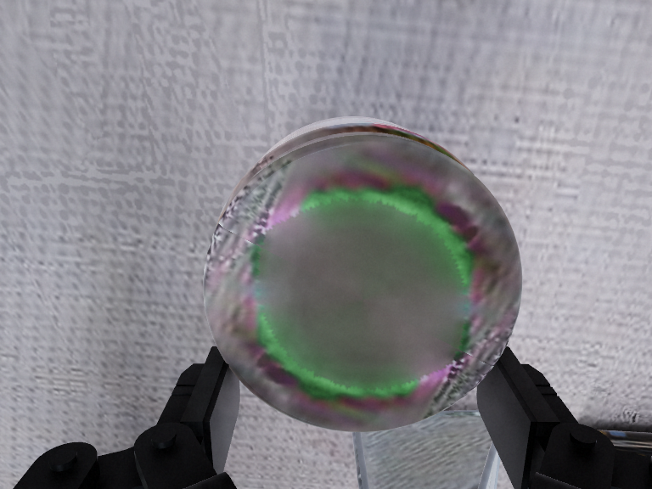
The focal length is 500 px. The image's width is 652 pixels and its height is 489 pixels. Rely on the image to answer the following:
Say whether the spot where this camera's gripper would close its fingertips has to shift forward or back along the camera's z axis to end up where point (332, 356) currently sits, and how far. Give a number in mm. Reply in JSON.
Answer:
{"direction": "back", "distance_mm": 18}

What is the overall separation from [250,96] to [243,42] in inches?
1.07

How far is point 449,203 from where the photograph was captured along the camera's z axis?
0.122 meters

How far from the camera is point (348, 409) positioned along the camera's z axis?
13.9cm

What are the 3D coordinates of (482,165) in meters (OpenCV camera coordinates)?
(0.088, -0.045, 0.284)

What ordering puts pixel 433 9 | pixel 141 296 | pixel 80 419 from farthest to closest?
pixel 80 419
pixel 141 296
pixel 433 9

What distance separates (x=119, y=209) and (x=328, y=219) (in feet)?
0.689

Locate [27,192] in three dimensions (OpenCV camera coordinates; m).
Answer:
(-0.173, -0.030, 0.291)

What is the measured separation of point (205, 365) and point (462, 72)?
211 mm

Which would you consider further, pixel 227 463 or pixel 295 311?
pixel 227 463

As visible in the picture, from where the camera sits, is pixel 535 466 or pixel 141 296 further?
pixel 141 296

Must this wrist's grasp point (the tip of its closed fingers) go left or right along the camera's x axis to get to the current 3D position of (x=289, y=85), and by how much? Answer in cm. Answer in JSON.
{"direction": "left", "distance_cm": 3.0}

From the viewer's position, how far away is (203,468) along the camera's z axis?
0.098 m

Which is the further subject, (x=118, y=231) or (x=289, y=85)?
(x=118, y=231)

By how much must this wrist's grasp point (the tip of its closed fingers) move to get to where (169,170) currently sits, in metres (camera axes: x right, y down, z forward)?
(-0.099, -0.081, 0.134)

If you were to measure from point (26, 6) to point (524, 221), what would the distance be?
295 millimetres

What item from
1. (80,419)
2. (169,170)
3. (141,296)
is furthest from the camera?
(80,419)

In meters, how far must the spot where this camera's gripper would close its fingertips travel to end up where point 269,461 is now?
0.229

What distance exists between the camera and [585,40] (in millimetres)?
264

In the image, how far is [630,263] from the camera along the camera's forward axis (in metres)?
0.301

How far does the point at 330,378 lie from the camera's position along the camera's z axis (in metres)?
0.136

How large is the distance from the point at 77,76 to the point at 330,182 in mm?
217

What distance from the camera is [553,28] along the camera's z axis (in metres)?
0.262

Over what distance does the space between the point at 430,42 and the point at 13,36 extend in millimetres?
221

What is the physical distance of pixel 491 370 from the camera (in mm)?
140

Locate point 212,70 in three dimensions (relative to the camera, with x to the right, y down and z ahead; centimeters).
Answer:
(-6.1, -9.4, 27.0)

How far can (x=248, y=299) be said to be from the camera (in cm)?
12.9
